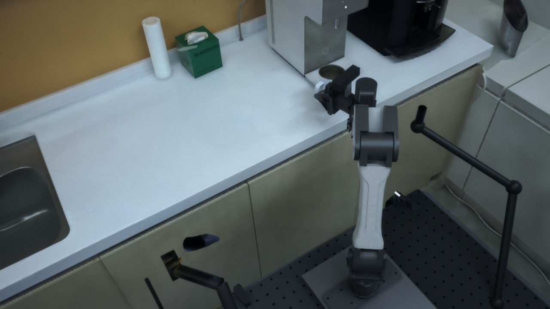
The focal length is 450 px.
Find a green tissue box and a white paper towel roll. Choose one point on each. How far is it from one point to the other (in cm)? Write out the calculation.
Green tissue box: at (192, 54), depth ~ 153.7 cm
White paper towel roll: at (157, 36), depth ~ 149.0 cm
Offset across the image ~ 11.9 cm
Depth offset = 153.7 - 149.0 = 4.7 cm
Straight-line distance = sqrt(offset across the image**2 + depth offset**2) = sqrt(11.9**2 + 4.7**2) = 12.8 cm
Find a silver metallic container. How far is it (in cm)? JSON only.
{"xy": [516, 12], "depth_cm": 183.3}
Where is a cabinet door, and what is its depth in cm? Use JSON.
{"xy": [299, 219], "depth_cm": 169.5}
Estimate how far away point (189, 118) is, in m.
1.47
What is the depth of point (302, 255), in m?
1.21
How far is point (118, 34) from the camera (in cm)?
150.8
